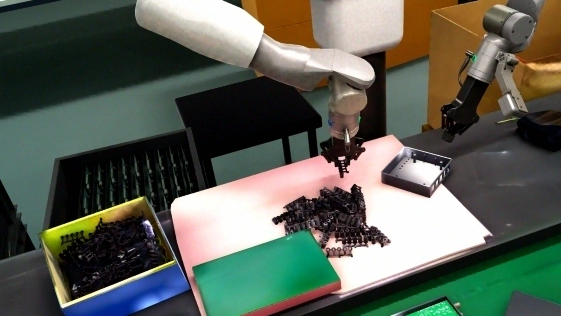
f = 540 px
**Question:** How far away from the viewer does the green slab located at 233,278 sit?
**Answer:** The z-distance from the camera to the green slab located at 233,278 is 0.93 meters.

**Question:** Between pixel 401,190 and pixel 114,180, what's closest to the camera?
**Answer:** Of pixel 401,190 and pixel 114,180, nearest the camera position is pixel 401,190.

**Question:** What depth does the camera see pixel 218,200 at?
**Answer:** Measured from the camera, pixel 218,200 is 1.15 meters away.

**Question:** Okay, pixel 459,60 versus pixel 529,310: which one's closer to the camera?
**Answer:** From the camera's viewpoint, the closer of pixel 459,60 and pixel 529,310 is pixel 529,310.

**Question:** Is pixel 450,48 in excess of 1.2 meters from the lens?
**Answer:** Yes

**Question:** Check whether the distance from the camera to pixel 109,158 is below 3 meters.
**Answer:** Yes

